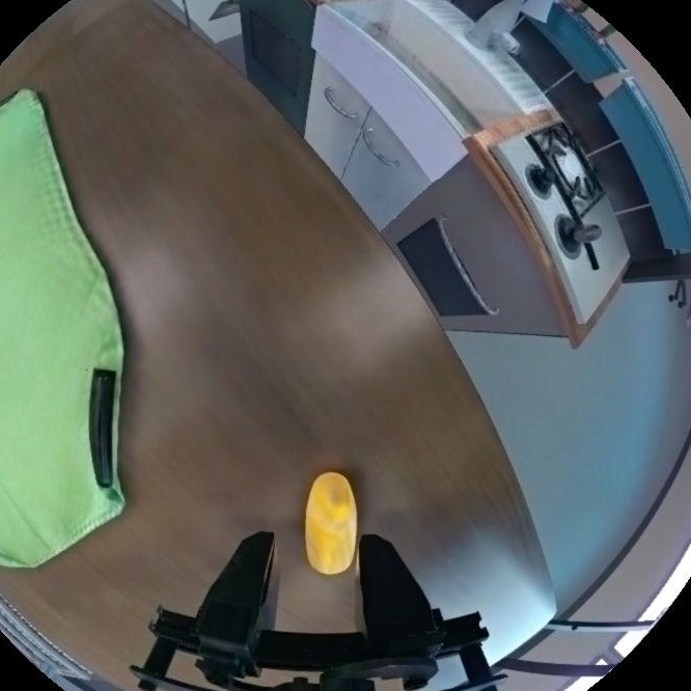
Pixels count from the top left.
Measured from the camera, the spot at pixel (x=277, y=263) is 9.6 cm away.
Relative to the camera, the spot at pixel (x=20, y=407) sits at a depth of 7.2 cm.
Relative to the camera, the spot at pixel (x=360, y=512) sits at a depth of 10.9 cm.
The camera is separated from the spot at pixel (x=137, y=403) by 8.9 cm.
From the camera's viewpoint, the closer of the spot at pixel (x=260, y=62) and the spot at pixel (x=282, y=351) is the spot at pixel (x=282, y=351).
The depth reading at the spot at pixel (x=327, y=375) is 10.2 cm.
